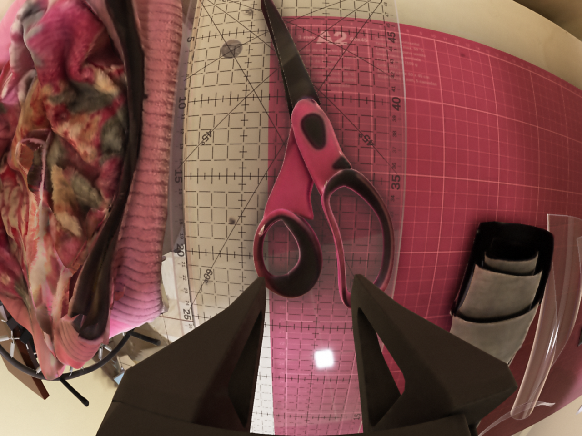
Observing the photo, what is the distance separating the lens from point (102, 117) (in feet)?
0.519

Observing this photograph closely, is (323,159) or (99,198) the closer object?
(323,159)

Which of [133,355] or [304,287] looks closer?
[304,287]

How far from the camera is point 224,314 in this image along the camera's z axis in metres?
0.073

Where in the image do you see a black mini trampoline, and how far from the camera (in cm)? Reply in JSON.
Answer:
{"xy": [72, 374], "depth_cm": 59.4}

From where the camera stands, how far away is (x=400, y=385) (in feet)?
0.567

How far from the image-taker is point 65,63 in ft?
0.399

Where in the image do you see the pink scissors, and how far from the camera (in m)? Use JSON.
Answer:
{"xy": [312, 145], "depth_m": 0.136}

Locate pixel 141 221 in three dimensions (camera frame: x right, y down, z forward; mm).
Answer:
(-119, 3, 185)

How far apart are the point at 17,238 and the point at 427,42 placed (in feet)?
1.525

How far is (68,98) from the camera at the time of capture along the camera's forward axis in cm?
14.3

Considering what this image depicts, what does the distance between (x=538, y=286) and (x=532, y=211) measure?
0.064 meters

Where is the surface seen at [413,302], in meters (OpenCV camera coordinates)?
(0.085, 0.059, 0.162)

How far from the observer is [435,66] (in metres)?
0.138

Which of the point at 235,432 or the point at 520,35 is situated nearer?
the point at 235,432

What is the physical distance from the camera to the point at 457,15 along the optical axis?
0.130 metres

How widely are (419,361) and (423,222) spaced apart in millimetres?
125

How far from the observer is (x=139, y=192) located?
0.178 meters

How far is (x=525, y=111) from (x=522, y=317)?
154 mm
